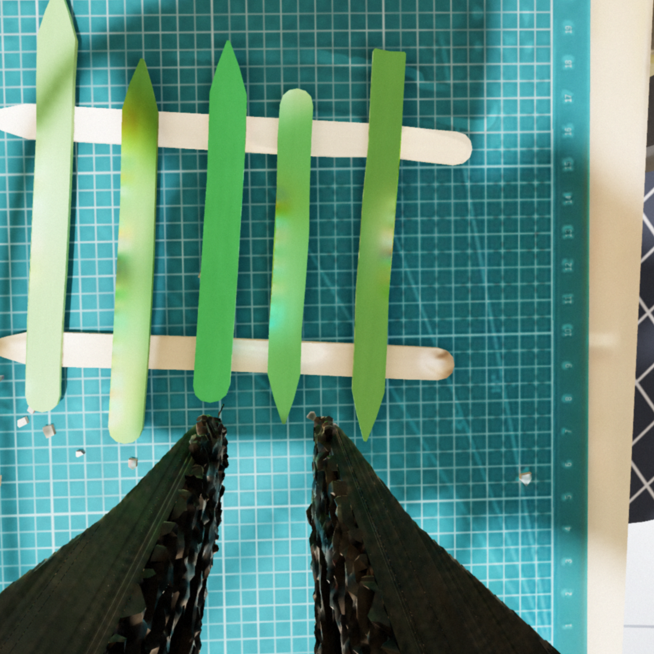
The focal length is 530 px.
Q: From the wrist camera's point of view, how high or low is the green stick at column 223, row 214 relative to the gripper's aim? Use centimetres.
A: 2.2 up
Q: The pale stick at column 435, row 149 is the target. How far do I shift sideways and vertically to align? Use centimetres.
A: 4.6 right and 3.8 up
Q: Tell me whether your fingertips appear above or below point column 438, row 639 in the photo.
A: above
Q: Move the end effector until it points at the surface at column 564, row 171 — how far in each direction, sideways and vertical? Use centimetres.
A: 8.5 right and 3.1 up
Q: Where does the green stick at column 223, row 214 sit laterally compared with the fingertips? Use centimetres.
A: 1.5 left
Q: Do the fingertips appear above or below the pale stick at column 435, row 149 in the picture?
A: below
